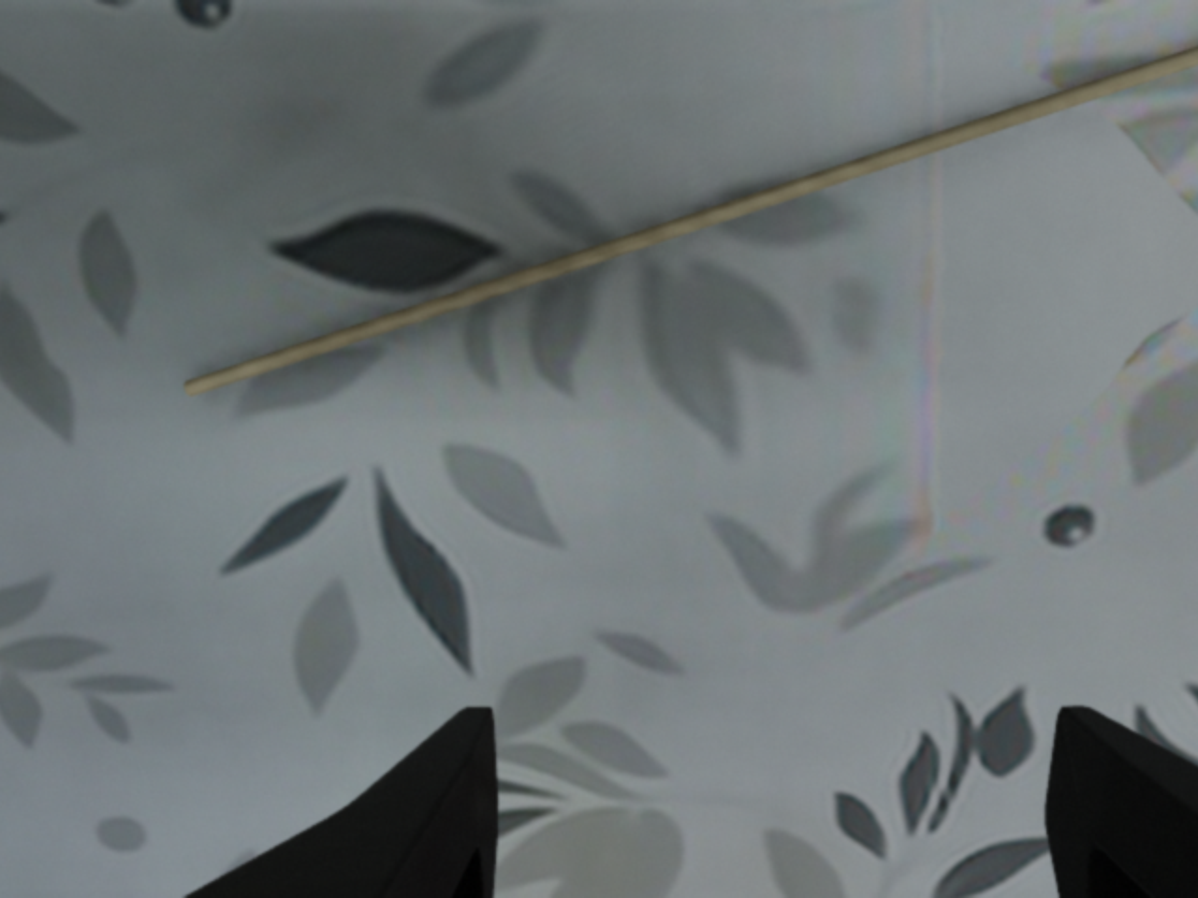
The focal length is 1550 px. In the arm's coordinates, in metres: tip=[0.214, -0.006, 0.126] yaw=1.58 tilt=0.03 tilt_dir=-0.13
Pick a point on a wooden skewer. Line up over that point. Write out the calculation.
Wooden skewer: at (897, 154)
Where the gripper would land: (725, 304)
Error right in the image: about 0.027 m
Error up in the image: about 0.027 m
Image right, in the arm's axes = (cos(yaw), sin(yaw)) = (cos(1.58), sin(1.58)) = (-0.009, 1.000)
Image up, in the arm's axes = (-sin(yaw), cos(yaw)) = (-1.000, -0.009)
Move = error right * image right + error up * image up = 0.027 * (-0.009, 1.000) + 0.027 * (-1.000, -0.009) = (-0.027, 0.027) m
Target = tip + move = (0.214, -0.006) + (-0.027, 0.027) = (0.187, 0.021) m
Length of the move = sqrt((-0.027)^2 + 0.027^2) = 0.038 m
Lined up to begin with (within 0.02 m)? 0.038 >= 0.02, so no
